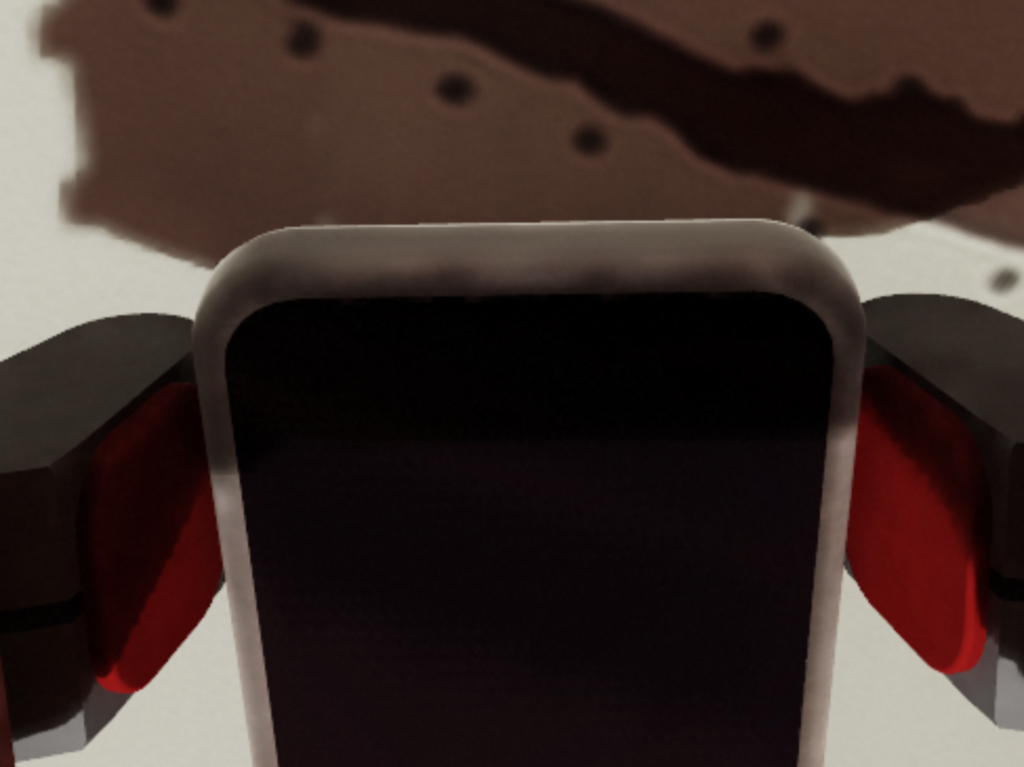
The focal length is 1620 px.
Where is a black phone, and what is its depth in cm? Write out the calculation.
Location: (442, 650)
Edges: (219, 539), (846, 539)
Span in pixels = 846 - 219 = 627 px
True span ≈ 7.6 cm
Depth = focal length · true span / span in pixels = 1620 · 7.6 / 627 = 19.6 cm
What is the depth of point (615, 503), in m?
0.193
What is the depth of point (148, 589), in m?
0.184
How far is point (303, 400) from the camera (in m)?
0.186
